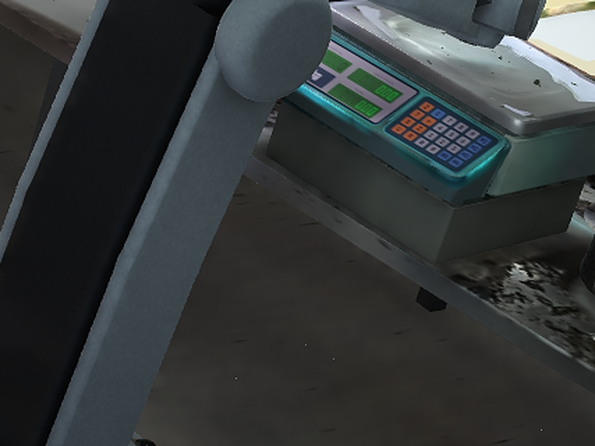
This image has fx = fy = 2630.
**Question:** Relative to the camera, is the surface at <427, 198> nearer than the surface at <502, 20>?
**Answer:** No

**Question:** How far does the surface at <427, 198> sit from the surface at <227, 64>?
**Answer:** Approx. 0.38 m

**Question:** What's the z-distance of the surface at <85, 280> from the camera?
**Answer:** Approx. 2.91 m

